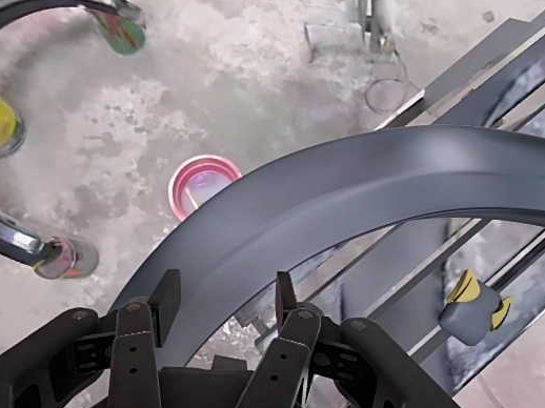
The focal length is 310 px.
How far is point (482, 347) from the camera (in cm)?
37.9
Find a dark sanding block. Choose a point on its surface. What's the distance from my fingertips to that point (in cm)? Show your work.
Where the fingertips would meet: pixel (228, 285), depth: about 16.9 cm
Dark sanding block: pixel (472, 318), depth: about 36.8 cm
Ahead = object depth - fingertip depth = 36.8 - 16.9 = 19.9 cm
Right of the fingertips: about 28.2 cm
Down from the fingertips: about 7.8 cm
Distance = sqrt(ahead^2 + right^2 + down^2) = sqrt(19.9^2 + 28.2^2 + 7.8^2) = 35.4 cm
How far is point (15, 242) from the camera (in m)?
1.031
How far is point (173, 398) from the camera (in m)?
0.084
